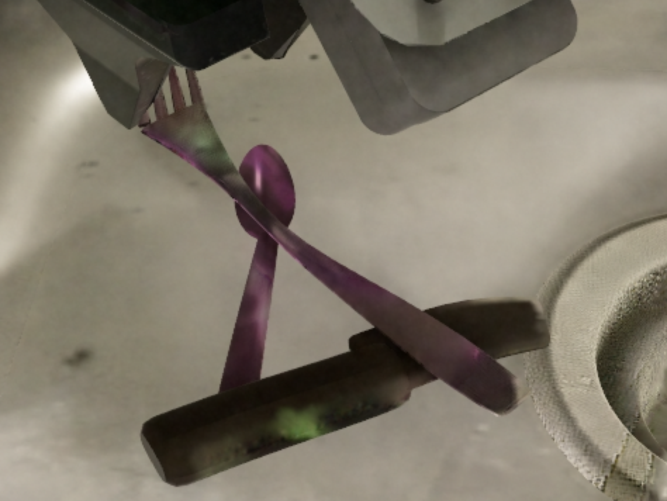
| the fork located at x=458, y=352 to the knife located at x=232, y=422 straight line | 6.2 cm |
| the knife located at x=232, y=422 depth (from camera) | 32.1 cm |
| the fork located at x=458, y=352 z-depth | 33.7 cm |
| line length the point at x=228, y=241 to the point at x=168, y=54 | 12.1 cm |
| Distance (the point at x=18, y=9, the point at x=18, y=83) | 2.7 cm |
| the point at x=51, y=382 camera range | 34.7 cm |
